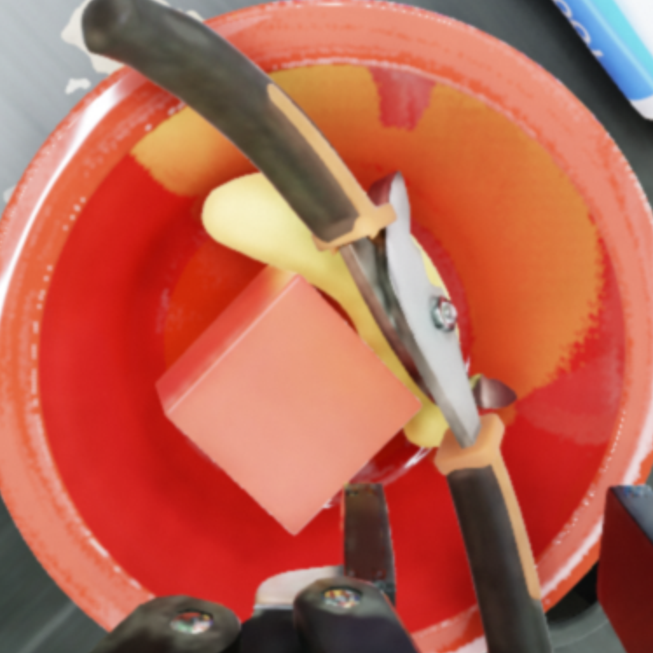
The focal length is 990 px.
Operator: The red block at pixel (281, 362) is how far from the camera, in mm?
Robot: 241 mm
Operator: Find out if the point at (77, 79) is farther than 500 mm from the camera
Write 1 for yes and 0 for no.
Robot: 0
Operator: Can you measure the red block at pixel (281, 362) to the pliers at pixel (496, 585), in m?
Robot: 0.080 m
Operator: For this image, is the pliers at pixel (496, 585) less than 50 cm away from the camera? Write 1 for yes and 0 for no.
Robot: 1
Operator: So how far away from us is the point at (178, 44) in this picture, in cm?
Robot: 20.0 cm
